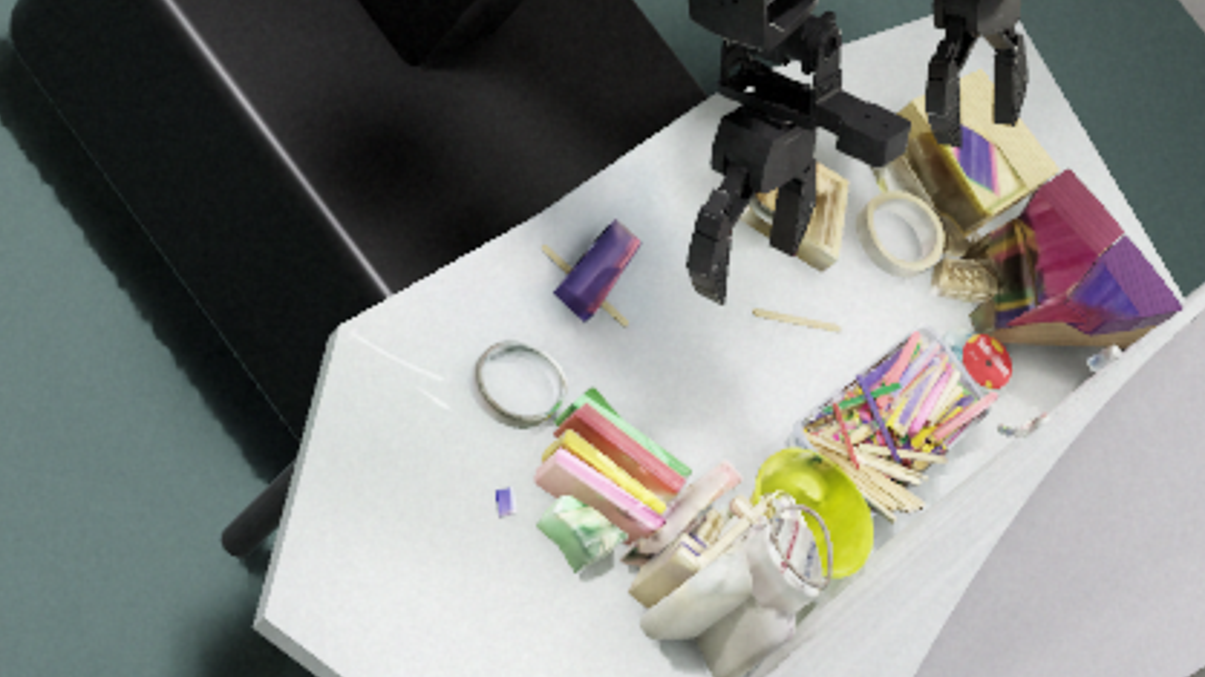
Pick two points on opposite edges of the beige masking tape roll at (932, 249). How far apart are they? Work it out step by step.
Real size: about 9.3 cm
Edge pixels: (868, 202), (930, 264)
Size in pixels = sqrt((930 - 868)^2 + (264 - 202)^2) = 88 px
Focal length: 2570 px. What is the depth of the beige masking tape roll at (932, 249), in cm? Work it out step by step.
Distance from the camera = focal length * real size / size in pixels = 2570 * 9.3 / 88 = 271.6 cm
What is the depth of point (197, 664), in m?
2.470
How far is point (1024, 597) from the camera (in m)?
1.722
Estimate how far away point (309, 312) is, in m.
2.497
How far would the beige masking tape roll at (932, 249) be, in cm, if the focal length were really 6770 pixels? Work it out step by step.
Distance from the camera = focal length * real size / size in pixels = 6770 * 9.3 / 88 = 715.5 cm
